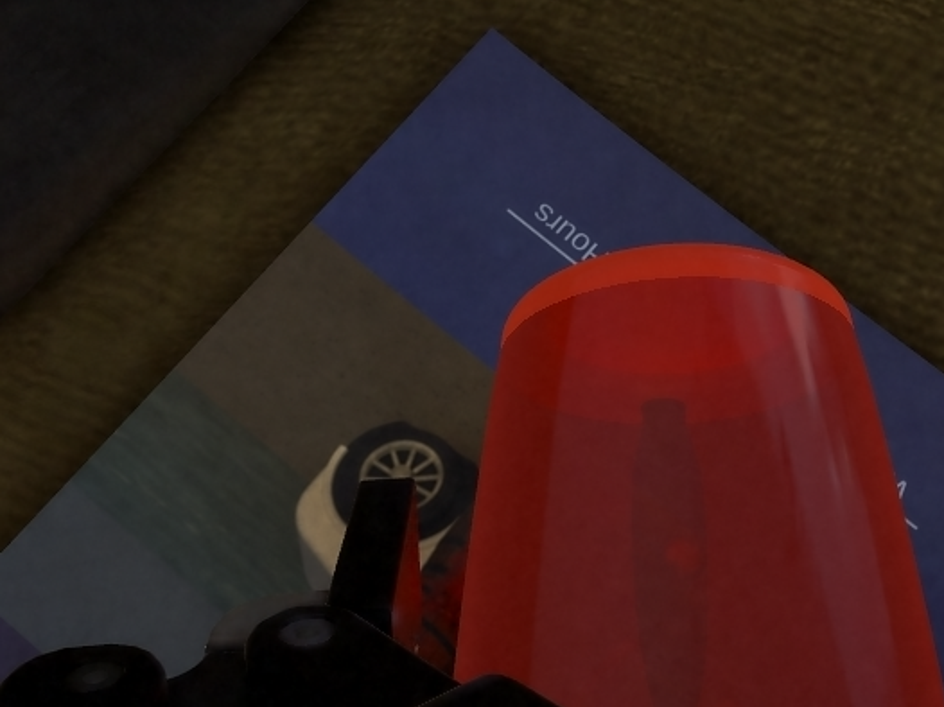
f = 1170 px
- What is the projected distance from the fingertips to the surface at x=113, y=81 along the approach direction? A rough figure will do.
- 0.09 m ahead.
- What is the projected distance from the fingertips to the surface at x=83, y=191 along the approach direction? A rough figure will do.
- 0.08 m ahead.
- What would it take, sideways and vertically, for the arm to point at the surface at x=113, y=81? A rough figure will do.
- That's 0.10 m left and 0.05 m up.
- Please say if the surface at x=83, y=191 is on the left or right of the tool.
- Left, I think.
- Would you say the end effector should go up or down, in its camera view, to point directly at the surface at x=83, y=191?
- Shift up.
